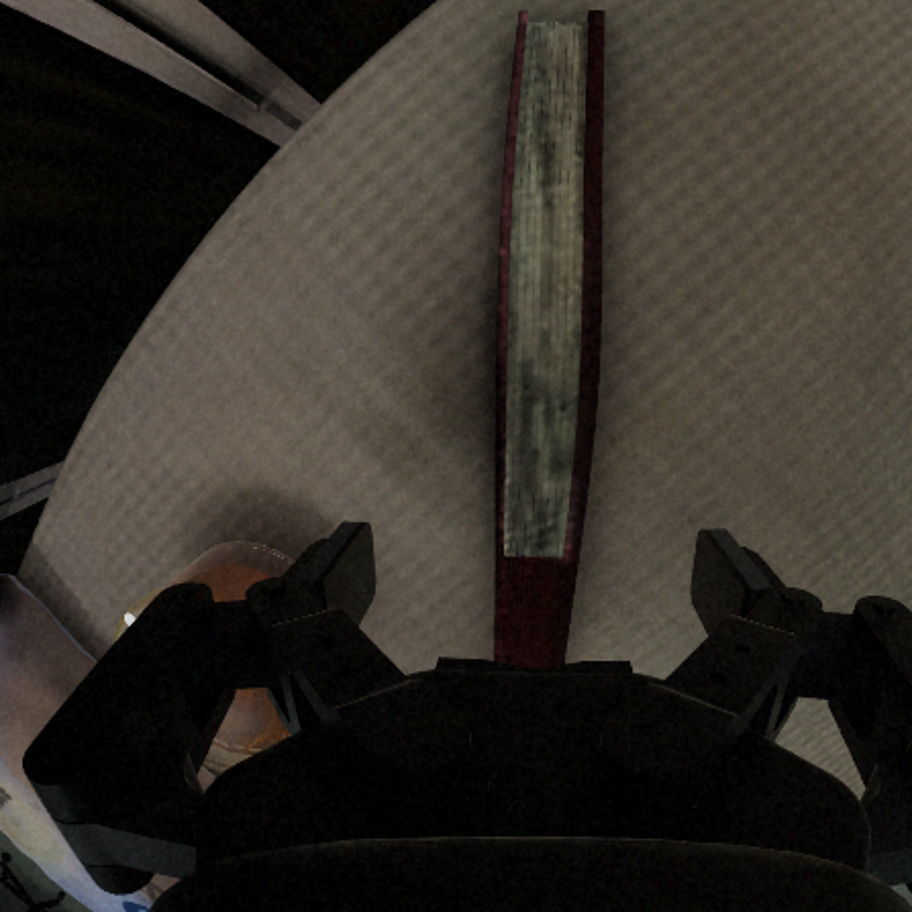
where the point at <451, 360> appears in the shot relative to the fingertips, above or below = above
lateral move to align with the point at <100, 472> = 202 mm to the left
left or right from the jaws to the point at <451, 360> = left
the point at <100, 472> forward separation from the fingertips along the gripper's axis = 63 mm
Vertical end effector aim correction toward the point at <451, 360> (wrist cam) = up
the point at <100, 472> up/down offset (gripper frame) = 2 mm up
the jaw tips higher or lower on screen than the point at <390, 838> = higher
